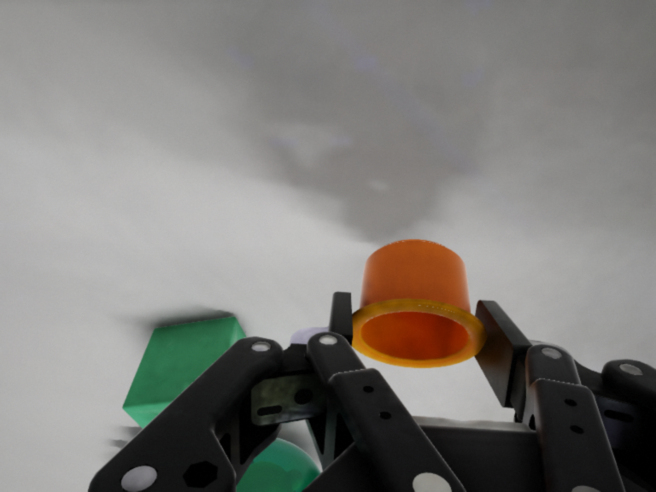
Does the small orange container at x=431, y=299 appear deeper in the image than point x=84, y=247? no
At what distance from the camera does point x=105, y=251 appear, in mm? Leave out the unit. 229
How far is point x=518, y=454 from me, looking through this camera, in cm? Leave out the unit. 8.6
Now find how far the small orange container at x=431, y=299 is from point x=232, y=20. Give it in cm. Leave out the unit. 12.1
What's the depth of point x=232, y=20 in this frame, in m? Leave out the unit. 0.155
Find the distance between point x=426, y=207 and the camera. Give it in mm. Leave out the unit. 206
